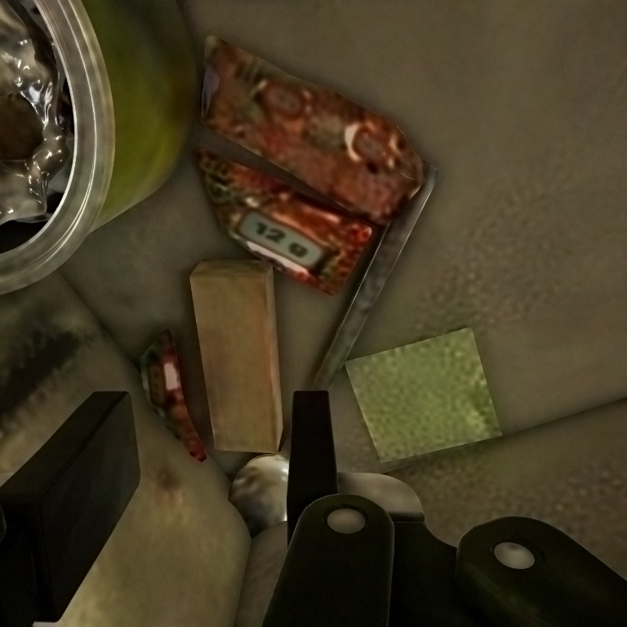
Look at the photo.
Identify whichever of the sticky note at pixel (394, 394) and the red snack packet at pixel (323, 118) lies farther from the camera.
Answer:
The sticky note.
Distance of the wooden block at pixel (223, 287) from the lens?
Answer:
Approx. 6.5 in.
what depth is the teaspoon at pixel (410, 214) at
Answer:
Approx. 6.2 in.
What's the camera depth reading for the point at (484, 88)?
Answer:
Approx. 5.6 in.
